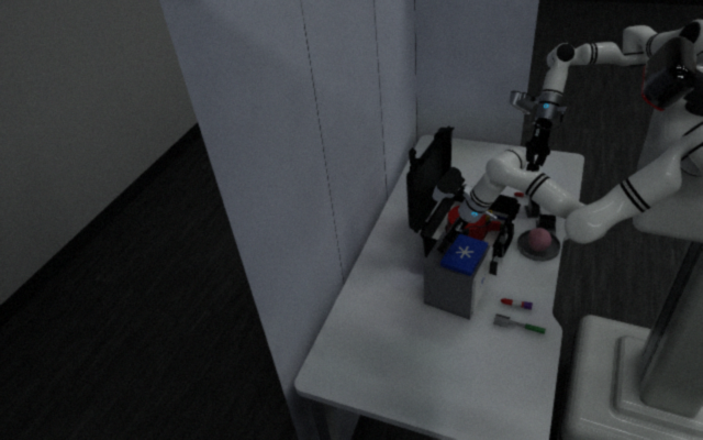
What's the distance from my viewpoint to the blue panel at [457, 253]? approximately 143 cm
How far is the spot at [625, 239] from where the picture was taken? approximately 268 cm
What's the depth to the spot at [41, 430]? approximately 219 cm
